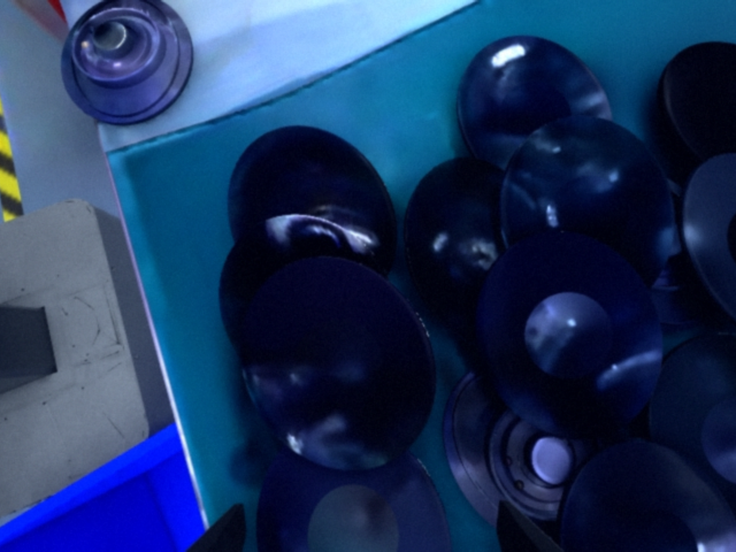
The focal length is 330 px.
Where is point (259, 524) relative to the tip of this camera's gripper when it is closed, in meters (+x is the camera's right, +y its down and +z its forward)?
(-0.041, 0.007, 0.005)

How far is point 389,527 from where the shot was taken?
120 mm

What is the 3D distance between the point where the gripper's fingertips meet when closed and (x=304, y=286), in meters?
0.084

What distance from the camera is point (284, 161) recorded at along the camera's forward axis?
5.29 inches

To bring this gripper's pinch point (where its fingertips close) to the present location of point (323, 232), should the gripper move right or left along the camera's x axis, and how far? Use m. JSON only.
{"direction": "left", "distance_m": 0.018}

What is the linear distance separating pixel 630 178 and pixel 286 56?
0.173 metres

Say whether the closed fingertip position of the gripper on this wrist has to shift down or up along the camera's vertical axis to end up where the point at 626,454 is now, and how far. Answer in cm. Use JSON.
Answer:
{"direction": "up", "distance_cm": 2.1}

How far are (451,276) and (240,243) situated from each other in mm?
84

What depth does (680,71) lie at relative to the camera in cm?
15.6

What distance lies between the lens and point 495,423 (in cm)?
13.0

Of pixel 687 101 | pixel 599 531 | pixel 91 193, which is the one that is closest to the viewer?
pixel 599 531

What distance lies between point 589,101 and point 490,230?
3.14 inches

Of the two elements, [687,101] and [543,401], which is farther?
[687,101]

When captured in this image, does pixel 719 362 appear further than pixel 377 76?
No

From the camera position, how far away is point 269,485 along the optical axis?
0.123 m

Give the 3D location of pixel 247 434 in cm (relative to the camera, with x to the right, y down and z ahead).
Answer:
(-5.1, 6.7, 14.0)

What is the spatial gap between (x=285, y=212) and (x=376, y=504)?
0.390 feet

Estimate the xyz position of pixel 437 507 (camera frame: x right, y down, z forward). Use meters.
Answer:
(0.025, 0.085, 0.120)

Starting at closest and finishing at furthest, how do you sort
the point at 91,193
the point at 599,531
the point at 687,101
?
the point at 599,531 < the point at 687,101 < the point at 91,193

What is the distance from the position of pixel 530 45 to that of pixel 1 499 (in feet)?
2.918

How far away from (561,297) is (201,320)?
6.01 inches

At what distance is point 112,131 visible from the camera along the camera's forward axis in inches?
6.61

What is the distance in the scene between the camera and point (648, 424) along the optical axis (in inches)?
4.96

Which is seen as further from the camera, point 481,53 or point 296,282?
point 481,53

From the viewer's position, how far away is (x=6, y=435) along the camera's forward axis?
0.544 meters

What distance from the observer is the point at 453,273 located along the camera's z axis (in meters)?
0.133

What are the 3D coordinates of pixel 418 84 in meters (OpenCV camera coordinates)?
(0.026, -0.101, 0.173)
